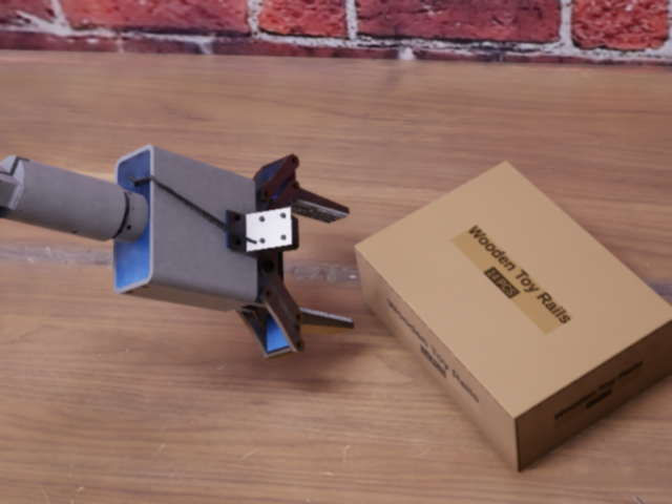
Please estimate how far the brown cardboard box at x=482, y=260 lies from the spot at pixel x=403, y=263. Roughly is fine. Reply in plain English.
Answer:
About 6cm.
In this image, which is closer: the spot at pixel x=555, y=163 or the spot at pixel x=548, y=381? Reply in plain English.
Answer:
The nearer one is the spot at pixel x=548, y=381.
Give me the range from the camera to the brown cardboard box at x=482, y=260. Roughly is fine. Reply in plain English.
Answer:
That's 99cm.
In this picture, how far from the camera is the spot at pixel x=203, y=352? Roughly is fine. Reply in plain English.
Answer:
The spot at pixel x=203, y=352 sits about 106cm away.
